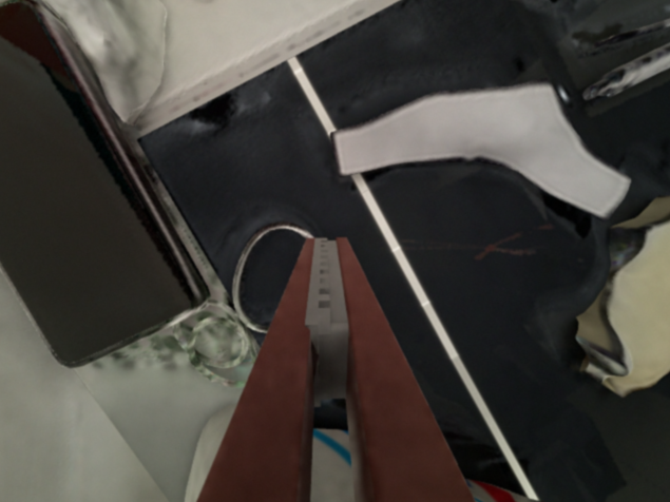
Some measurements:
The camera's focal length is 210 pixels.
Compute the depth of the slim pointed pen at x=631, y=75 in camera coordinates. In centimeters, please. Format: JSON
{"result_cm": 10.5}
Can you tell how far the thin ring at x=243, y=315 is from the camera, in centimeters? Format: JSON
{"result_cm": 10.7}
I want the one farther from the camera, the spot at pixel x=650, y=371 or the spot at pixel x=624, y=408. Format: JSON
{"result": "spot at pixel x=624, y=408"}
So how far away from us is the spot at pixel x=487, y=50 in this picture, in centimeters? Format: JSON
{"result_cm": 11.2}
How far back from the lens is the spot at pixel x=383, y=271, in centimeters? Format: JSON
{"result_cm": 11.4}
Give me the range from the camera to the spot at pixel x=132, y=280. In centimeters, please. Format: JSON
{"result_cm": 9.8}
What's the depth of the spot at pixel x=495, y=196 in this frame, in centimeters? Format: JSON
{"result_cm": 11.5}
